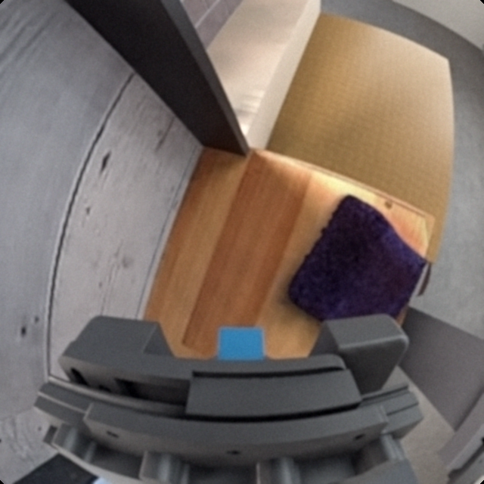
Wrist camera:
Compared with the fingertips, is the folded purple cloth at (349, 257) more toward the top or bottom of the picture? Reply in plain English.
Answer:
The folded purple cloth at (349, 257) is closer to the top edge than the fingertips.
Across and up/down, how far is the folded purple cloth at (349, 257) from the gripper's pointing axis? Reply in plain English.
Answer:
The alignment correction needed for the folded purple cloth at (349, 257) in the end effector's frame is 0.091 m to the right and 0.052 m up.
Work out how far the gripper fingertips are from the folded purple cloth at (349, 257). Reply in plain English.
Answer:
Around 0.118 m to the folded purple cloth at (349, 257).
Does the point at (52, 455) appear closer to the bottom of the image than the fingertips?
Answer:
Yes.
